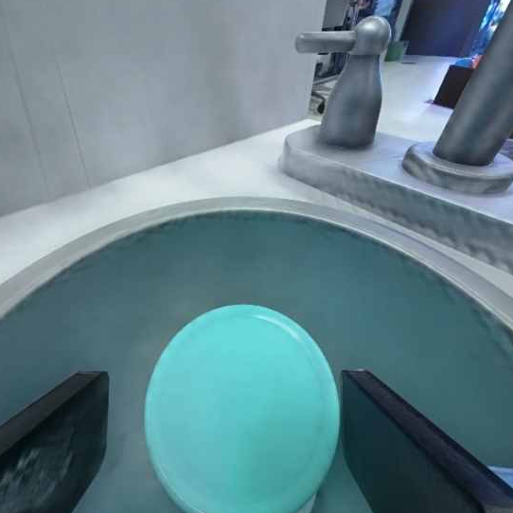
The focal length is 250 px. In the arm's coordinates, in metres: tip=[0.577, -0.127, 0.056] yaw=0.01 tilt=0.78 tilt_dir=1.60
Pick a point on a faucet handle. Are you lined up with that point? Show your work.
Faucet handle: pixel (351, 114)
Spot straight below the gripper: (229, 442)
Offset right in the image ≈ 0.058 m
Offset up in the image ≈ 0.105 m
Image right, in the arm's axes = (cos(yaw), sin(yaw)) = (cos(0.01), sin(0.01)) = (1.000, 0.010)
Image up, in the arm's axes = (-sin(yaw), cos(yaw)) = (-0.010, 1.000)
Move = offset right × image right + offset up × image up = 0.058 × (1.000, 0.010) + 0.105 × (-0.010, 1.000) = (0.057, 0.106) m
Goal = tip + move = (0.577, -0.127) + (0.057, 0.106) = (0.634, -0.021) m
Length of the move = √(0.057² + 0.106²) = 0.120 m
Lined up (within 0.02 m)? 0.120 ≥ 0.02, so no
